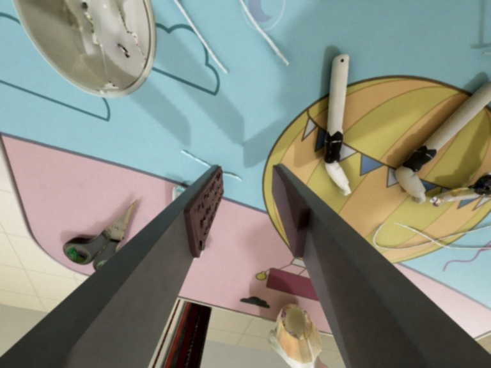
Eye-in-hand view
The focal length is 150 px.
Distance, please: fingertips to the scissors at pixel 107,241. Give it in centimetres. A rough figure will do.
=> roughly 16 centimetres
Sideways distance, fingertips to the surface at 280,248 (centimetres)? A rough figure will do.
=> 3 centimetres to the right
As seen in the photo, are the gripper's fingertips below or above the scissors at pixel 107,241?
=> above
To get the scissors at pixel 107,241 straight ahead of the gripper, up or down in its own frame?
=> down
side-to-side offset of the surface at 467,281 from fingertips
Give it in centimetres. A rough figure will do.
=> 25 centimetres to the right
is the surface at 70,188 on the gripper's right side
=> no
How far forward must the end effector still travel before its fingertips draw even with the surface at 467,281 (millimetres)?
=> roughly 31 millimetres
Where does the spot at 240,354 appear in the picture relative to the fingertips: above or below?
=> below
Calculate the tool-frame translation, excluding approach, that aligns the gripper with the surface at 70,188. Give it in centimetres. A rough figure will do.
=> 16 centimetres to the left, 2 centimetres down
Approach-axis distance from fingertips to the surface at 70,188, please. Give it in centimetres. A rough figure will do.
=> roughly 3 centimetres
